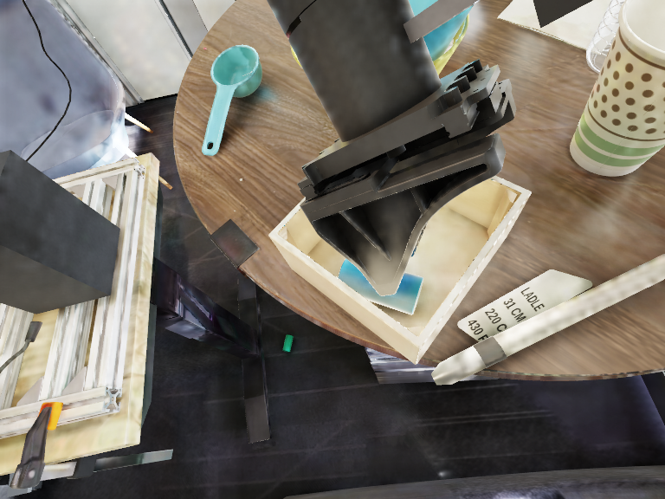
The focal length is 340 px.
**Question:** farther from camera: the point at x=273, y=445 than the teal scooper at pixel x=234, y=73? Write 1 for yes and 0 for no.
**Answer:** 1

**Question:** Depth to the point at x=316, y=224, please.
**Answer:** Approximately 189 mm.

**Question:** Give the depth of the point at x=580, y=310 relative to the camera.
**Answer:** It's about 225 mm away.

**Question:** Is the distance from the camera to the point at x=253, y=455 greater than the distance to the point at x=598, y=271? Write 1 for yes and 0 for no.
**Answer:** 1

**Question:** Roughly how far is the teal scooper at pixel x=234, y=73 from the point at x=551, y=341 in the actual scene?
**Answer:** Roughly 451 mm.

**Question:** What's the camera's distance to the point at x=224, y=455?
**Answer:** The depth is 1175 mm.

